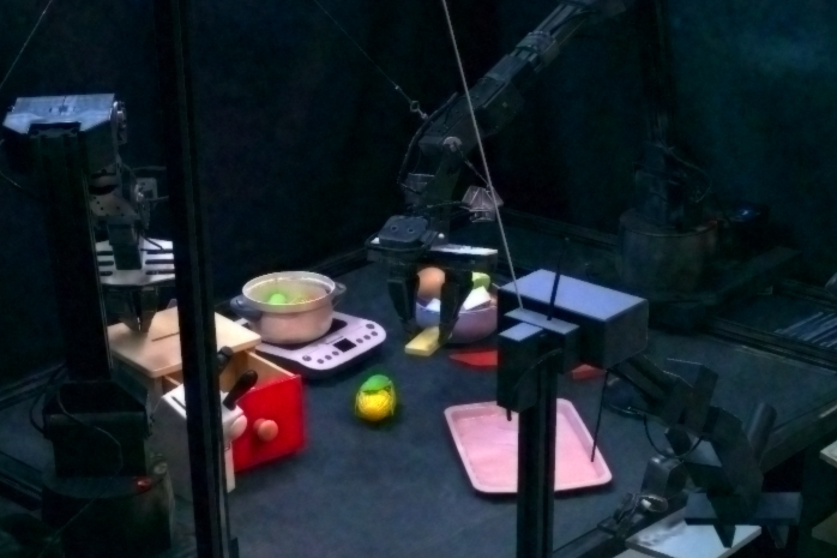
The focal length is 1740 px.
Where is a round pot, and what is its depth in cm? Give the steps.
Location: (288, 321)
Edge pixels: (230, 307), (333, 307)
Apparent size = 333 − 230 = 103 px
Actual size ≈ 12.9 cm
Depth = focal length × actual size ÷ apparent size = 1740 × 12.9 ÷ 103 = 217.9 cm
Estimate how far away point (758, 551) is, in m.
2.580
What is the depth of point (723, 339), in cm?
220.4
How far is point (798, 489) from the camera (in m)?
2.490
